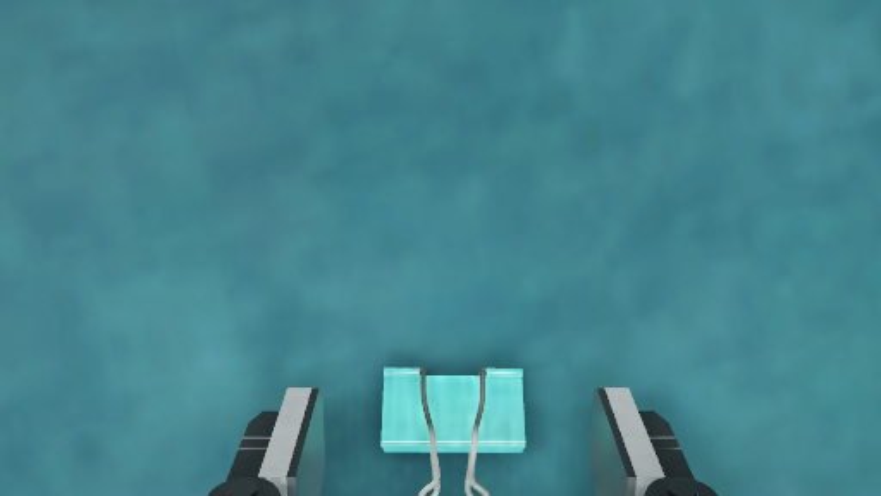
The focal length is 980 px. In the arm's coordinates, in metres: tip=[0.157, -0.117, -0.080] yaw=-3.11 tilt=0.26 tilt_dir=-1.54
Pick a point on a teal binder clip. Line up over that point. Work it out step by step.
Teal binder clip: at (451, 409)
Spot straight below the gripper: (457, 422)
Gap right in the picture ≈ -0.001 m
Gap up in the picture ≈ 0.003 m
Picture right, in the arm's axes = (cos(yaw), sin(yaw)) = (cos(-3.11), sin(-3.11)) = (-1.000, -0.032)
Picture up, in the arm's axes = (-sin(yaw), cos(yaw)) = (0.032, -1.000)
Move = gap right × picture right + gap up × picture up = -0.001 × (-1.000, -0.032) + 0.003 × (0.032, -1.000) = (0.001, -0.003) m
Target = tip + move = (0.157, -0.117) + (0.001, -0.003) = (0.158, -0.120) m
Length of the move = √(0.001² + (-0.003)²) = 0.003 m
Lined up before the move (within 0.02 m)? 0.003 < 0.02, so yes
